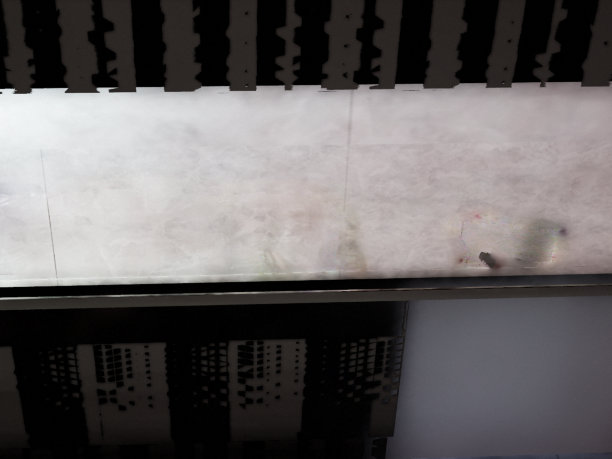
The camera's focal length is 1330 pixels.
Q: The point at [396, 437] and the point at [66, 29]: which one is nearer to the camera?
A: point at [66, 29]
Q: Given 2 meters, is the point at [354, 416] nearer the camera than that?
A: no
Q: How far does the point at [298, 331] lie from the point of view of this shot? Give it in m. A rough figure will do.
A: 4.1
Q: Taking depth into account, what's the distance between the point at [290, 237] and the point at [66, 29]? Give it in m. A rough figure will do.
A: 0.9
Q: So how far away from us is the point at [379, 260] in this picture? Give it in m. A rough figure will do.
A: 3.9
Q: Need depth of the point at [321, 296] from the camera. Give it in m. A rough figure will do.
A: 4.0
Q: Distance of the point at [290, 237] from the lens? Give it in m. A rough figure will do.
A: 3.8
